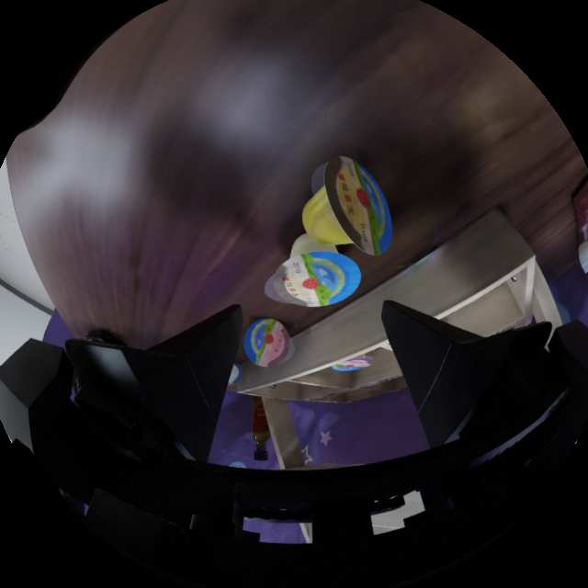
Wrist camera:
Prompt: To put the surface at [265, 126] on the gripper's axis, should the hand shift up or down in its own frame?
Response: up

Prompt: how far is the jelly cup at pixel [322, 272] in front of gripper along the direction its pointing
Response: 14 mm

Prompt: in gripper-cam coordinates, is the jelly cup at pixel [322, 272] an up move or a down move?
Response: up

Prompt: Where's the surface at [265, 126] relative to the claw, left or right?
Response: left

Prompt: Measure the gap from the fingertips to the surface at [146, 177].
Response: 122 mm

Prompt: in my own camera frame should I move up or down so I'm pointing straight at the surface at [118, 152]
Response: up

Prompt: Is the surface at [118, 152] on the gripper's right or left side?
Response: left

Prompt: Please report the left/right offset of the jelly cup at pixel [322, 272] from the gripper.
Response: right: 5 mm

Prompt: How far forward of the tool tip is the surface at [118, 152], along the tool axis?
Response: 6 mm

